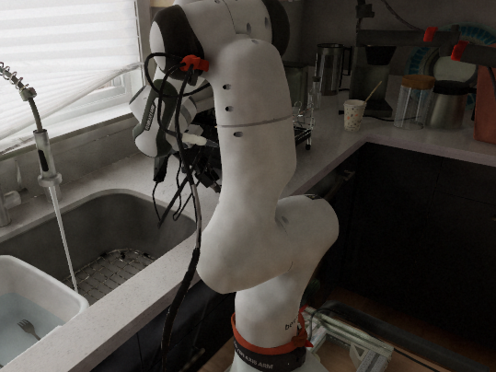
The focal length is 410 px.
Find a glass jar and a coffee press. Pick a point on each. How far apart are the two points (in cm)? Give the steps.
Glass jar: at (423, 88), depth: about 160.2 cm
Coffee press: at (328, 59), depth: about 210.3 cm
Gap in the image plane: about 36.3 cm
Depth gap = 210.3 - 160.2 = 50.1 cm
Total distance = sqrt(gap in the image plane^2 + depth gap^2) = sqrt(36.3^2 + 50.1^2) = 61.9 cm
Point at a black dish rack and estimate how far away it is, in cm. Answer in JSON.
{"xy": [307, 134], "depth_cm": 150.4}
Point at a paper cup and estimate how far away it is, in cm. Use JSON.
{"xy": [355, 109], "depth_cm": 165.0}
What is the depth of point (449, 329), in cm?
192.9
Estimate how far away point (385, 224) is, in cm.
184.4
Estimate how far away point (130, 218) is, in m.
1.356
